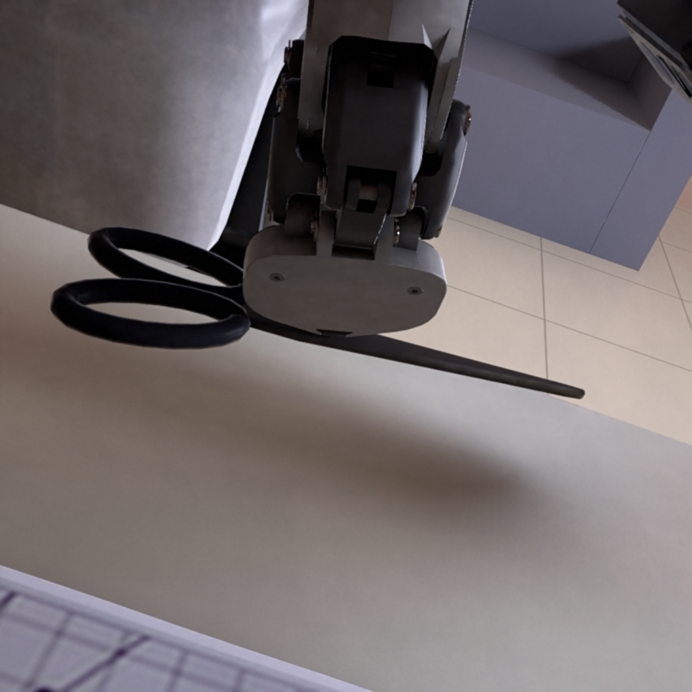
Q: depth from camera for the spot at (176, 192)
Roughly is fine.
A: about 17 inches
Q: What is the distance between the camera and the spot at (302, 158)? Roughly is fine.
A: about 8 inches
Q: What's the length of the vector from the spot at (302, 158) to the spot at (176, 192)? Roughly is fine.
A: about 9 inches
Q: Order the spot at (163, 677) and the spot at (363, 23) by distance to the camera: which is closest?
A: the spot at (163, 677)
